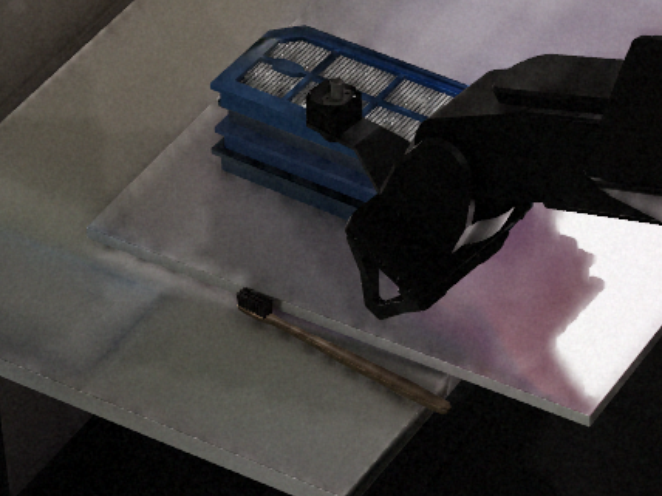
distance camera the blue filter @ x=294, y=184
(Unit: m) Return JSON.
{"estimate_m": 2.29}
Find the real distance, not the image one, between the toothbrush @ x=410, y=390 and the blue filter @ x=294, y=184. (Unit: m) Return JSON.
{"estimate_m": 0.20}
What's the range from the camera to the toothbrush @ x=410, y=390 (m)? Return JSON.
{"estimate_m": 2.16}
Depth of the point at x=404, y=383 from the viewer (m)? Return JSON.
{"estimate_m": 2.17}
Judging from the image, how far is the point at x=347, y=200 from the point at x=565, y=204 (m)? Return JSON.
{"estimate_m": 0.36}
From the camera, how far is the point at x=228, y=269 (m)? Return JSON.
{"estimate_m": 2.26}
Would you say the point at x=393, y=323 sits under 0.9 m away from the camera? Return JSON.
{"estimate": false}
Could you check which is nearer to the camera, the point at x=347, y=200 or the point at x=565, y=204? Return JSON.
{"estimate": "point at x=565, y=204"}
